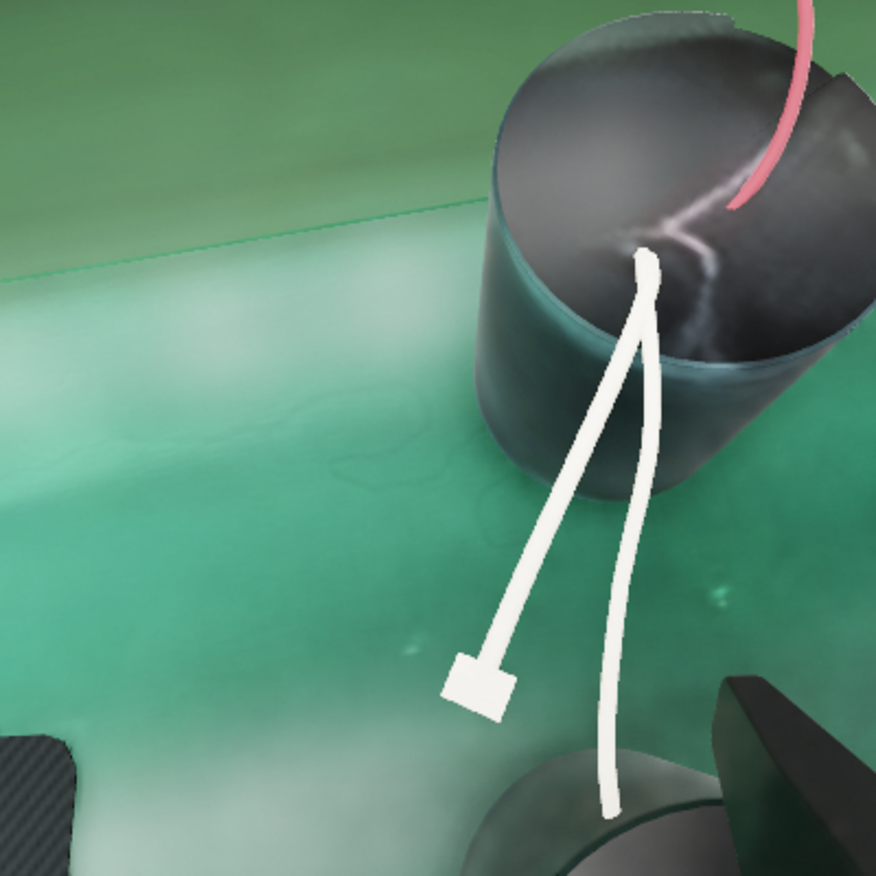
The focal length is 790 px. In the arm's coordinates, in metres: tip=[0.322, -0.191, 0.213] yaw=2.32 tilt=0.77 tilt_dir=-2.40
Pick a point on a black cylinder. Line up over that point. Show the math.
Black cylinder: pixel (634, 163)
Where the gripper would land: (408, 699)
Gap right in the picture ≈ 0.044 m
Gap up in the picture ≈ 0.093 m
Picture right, in the arm's axes = (cos(yaw), sin(yaw)) = (cos(2.32), sin(2.32)) = (-0.681, 0.732)
Picture up, in the arm's axes = (-sin(yaw), cos(yaw)) = (-0.732, -0.681)
Move = gap right × picture right + gap up × picture up = 0.044 × (-0.681, 0.732) + 0.093 × (-0.732, -0.681) = (-0.098, -0.031) m
Target = tip + move = (0.322, -0.191) + (-0.098, -0.031) = (0.224, -0.222) m
Length of the move = √((-0.098)² + (-0.031)²) = 0.103 m
Lined up before the move (within 0.02 m)? 0.103 ≥ 0.02, so no
